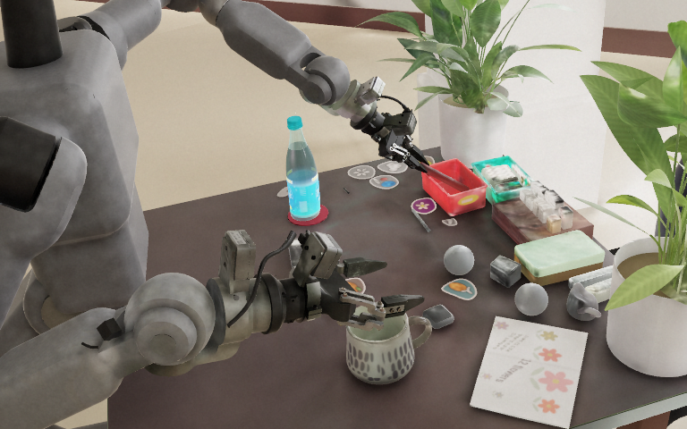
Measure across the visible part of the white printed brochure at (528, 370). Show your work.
True size ≈ 14.6 cm
Edges: (482, 361), (578, 380)
Size in pixels = √((578 - 482)² + (380 - 361)²) = 98 px
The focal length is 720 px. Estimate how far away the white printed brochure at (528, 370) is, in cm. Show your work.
Depth = focal length × true size / size in pixels = 720 × 14.6 / 98 = 107.3 cm
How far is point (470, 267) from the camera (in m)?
1.317
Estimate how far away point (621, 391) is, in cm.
106.9
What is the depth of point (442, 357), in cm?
116.3
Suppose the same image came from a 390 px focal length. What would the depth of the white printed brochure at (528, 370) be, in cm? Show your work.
Depth = focal length × true size / size in pixels = 390 × 14.6 / 98 = 58.1 cm
